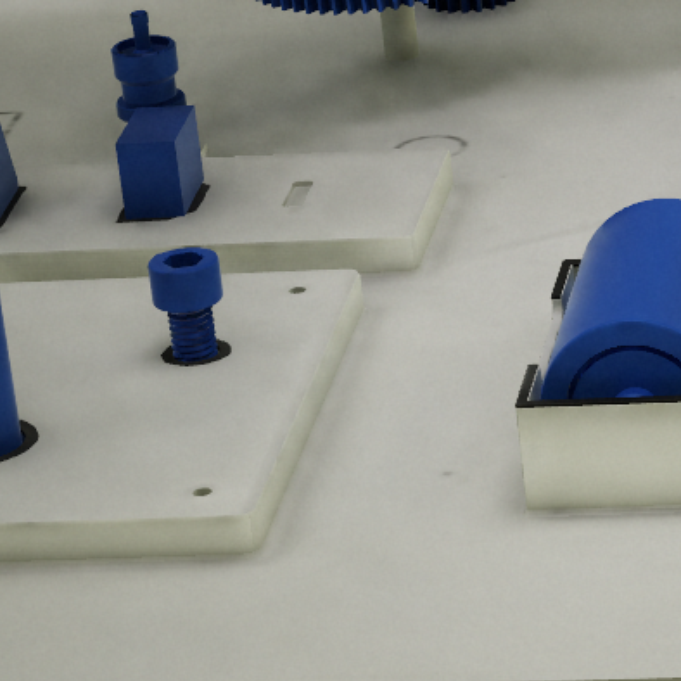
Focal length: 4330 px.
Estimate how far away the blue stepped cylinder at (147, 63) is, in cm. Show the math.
Actual span ~ 1.3 cm
Edges: (114, 69), (177, 58)
Span in pixels = sqrt((177 - 114)**2 + (69 - 58)**2) = 64 px
Depth = focal length * actual span / span in pixels = 4330 * 1.3 / 64 = 88.0 cm
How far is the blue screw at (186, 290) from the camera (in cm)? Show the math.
Actual span ~ 2.0 cm
Edges: (181, 249), (195, 361)
Span in pixels = sqrt((195 - 181)**2 + (361 - 249)**2) = 113 px
Depth = focal length * actual span / span in pixels = 4330 * 2.0 / 113 = 76.6 cm
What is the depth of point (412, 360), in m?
0.800
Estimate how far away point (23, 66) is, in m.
0.981
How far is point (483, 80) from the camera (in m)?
0.944
